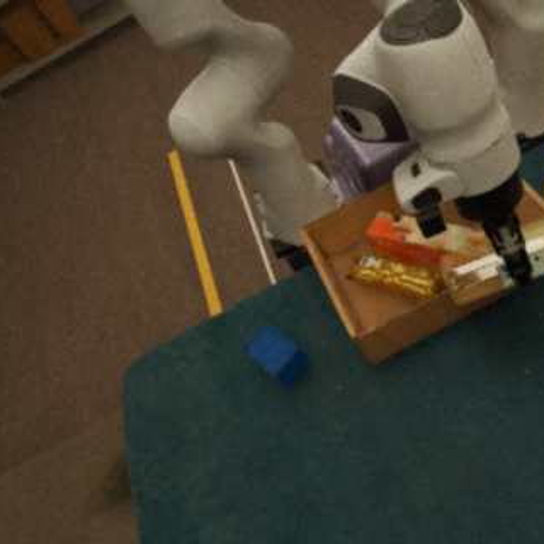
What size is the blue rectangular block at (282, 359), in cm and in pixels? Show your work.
True size ≈ 11.3 cm
Edge pixels: (251, 333), (300, 374)
Size in the image = √((300 − 251)² + (374 − 333)²) = 64 px
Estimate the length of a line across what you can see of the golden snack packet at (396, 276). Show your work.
True size ≈ 6.0 cm
Edge pixels: (393, 295), (400, 261)
Size in the image = √((400 − 393)² + (295 − 261)²) = 35 px
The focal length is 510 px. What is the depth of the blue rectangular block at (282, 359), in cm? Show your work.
Distance from the camera = focal length × true size / size in the image = 510 × 11.3 / 64 = 90.0 cm
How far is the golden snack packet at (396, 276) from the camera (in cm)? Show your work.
Distance from the camera = focal length × true size / size in the image = 510 × 6.0 / 35 = 87.4 cm
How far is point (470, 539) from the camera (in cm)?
68.7
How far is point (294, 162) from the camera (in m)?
0.91
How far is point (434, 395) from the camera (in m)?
0.81
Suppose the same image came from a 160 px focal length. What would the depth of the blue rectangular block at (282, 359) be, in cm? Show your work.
Distance from the camera = focal length × true size / size in the image = 160 × 11.3 / 64 = 28.2 cm
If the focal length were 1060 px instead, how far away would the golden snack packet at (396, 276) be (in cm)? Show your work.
Distance from the camera = focal length × true size / size in the image = 1060 × 6.0 / 35 = 181.7 cm
